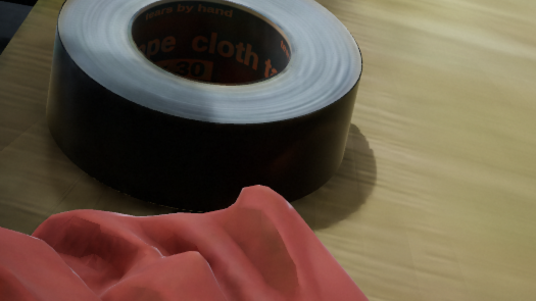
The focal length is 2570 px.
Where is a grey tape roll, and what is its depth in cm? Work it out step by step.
Position in the image: (196, 110)
Opposite edges: (51, 66), (353, 109)
Size in pixels = √((353 − 51)² + (109 − 66)²) = 305 px
True size ≈ 14.2 cm
Distance from the camera = focal length × true size / size in pixels = 2570 × 14.2 / 305 = 119.7 cm
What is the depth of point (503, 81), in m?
1.335
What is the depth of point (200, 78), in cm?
127.7
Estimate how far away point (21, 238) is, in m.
1.021
